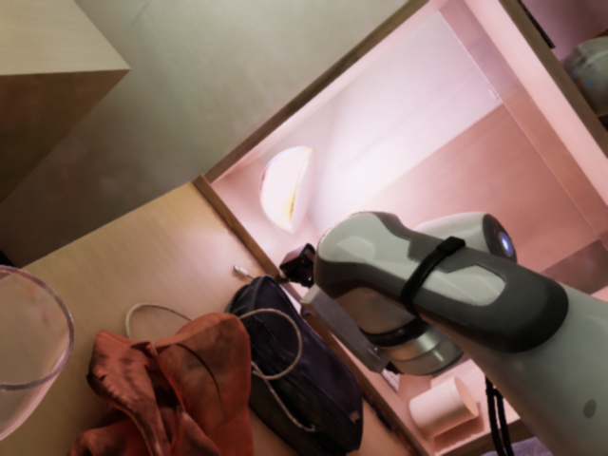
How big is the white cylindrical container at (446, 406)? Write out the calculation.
Actual span: about 11.0 cm
Opposite edges: (414, 422), (470, 393)
Span in pixels = sqrt((470 - 414)^2 + (422 - 393)^2) = 63 px
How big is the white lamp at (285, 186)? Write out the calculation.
Actual span: about 13.2 cm
Opposite edges: (276, 226), (295, 147)
Span in pixels = sqrt((295 - 276)^2 + (226 - 147)^2) = 81 px
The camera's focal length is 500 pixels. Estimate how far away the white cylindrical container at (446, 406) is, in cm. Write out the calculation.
Depth = focal length * actual span / span in pixels = 500 * 11.0 / 63 = 87.3 cm
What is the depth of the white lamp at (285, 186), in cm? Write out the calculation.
Depth = focal length * actual span / span in pixels = 500 * 13.2 / 81 = 81.5 cm
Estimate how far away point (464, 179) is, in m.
0.904
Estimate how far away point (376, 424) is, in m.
0.782
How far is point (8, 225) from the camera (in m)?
1.216
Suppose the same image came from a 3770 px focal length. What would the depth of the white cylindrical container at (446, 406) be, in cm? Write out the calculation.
Depth = focal length * actual span / span in pixels = 3770 * 11.0 / 63 = 658.3 cm
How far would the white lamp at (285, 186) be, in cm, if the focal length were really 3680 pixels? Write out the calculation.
Depth = focal length * actual span / span in pixels = 3680 * 13.2 / 81 = 599.7 cm
